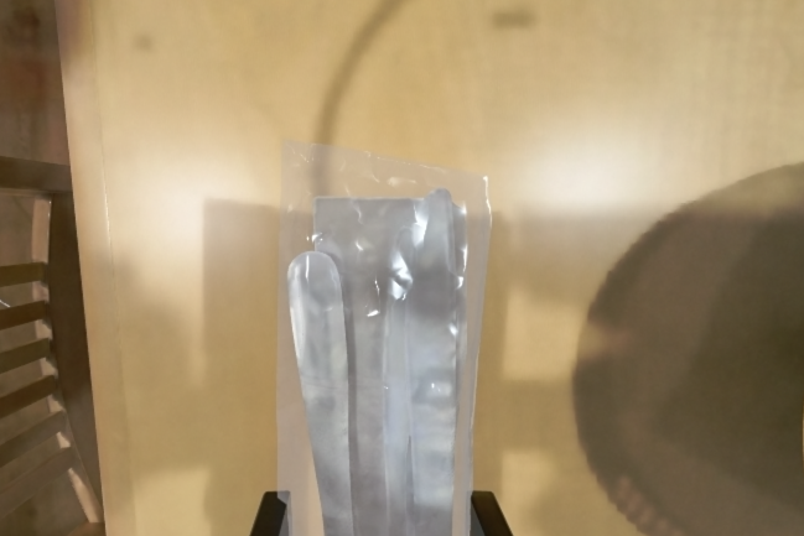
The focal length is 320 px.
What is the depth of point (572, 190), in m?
0.160
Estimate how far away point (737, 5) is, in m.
0.154
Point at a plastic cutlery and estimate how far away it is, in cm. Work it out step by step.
Pixel: (399, 524)
Edge pixels: (277, 426), (473, 432)
Size in the image = √((473 - 277)² + (432 - 426)²) = 196 px
Real size ≈ 5.0 cm
Depth = focal length × real size / size in the image = 320 × 5.0 / 196 = 8.2 cm
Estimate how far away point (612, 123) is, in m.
0.158
